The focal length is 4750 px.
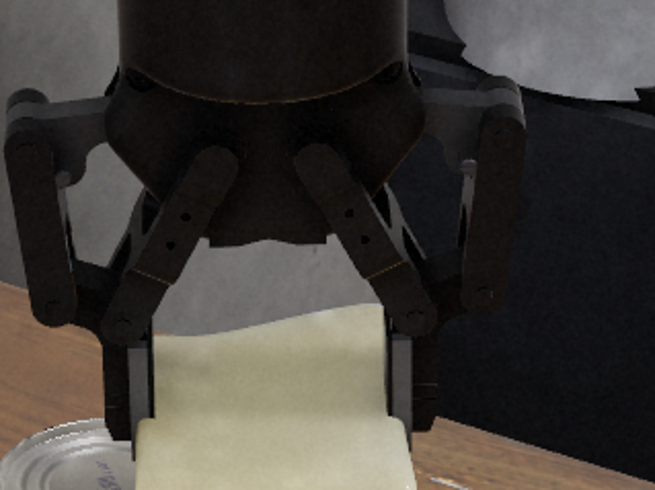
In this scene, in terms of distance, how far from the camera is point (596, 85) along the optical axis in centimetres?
180.4

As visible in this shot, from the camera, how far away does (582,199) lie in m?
1.826

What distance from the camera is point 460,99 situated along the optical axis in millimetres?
1243

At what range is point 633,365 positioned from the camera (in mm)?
1846

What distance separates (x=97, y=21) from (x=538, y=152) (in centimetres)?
67.7

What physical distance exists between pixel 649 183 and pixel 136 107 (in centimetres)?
60.0

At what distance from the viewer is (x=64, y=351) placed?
5.402ft

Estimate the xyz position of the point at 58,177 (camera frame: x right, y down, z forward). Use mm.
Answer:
(-70, -18, 1238)

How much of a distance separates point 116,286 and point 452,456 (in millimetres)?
341

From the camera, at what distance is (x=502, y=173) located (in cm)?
124.2

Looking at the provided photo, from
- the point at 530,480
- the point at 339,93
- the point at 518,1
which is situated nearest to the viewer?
the point at 339,93

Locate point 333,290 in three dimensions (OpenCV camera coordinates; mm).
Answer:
(4, 26, 2746)

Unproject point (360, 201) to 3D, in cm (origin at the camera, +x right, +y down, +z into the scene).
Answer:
(0.9, -1.1, 123.9)

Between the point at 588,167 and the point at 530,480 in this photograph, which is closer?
the point at 530,480

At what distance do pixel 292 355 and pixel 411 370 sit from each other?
1.96 inches

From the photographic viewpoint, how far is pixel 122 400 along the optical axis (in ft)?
4.188

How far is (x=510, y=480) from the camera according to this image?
1564 mm

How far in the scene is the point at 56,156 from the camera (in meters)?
1.243

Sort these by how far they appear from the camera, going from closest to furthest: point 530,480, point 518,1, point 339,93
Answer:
point 339,93 → point 530,480 → point 518,1

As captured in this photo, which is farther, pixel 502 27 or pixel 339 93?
pixel 502 27

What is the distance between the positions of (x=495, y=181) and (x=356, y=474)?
3.43 inches

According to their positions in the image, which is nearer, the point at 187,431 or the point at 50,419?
the point at 187,431
